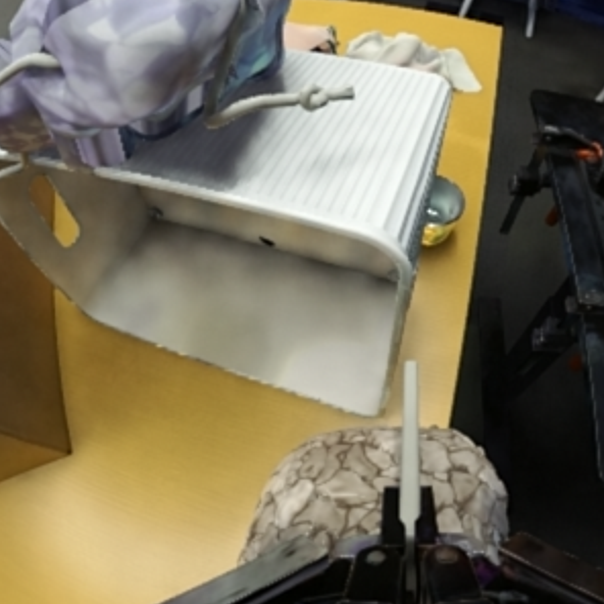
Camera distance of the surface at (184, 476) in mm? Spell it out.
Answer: Four hundred forty-three millimetres
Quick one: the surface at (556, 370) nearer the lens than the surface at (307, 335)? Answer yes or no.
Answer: No
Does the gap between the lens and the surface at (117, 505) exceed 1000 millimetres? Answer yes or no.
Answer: No
